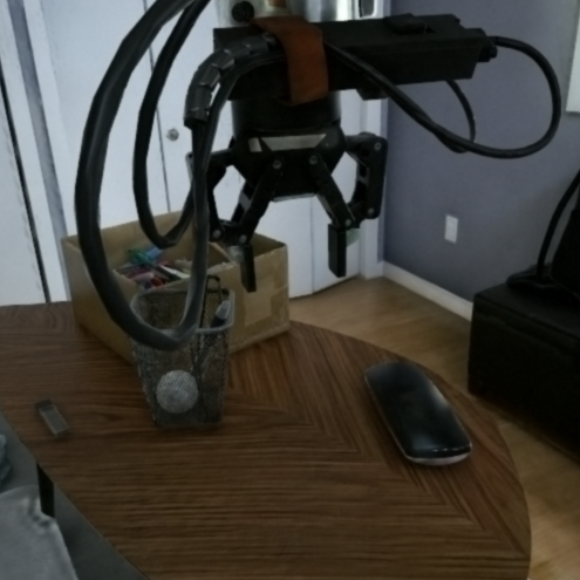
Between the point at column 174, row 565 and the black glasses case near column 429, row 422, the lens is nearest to the point at column 174, row 565.
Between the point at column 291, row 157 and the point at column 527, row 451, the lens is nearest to the point at column 291, row 157.
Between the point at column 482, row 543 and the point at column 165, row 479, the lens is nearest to the point at column 482, row 543.
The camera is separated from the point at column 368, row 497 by 50.7 centimeters.
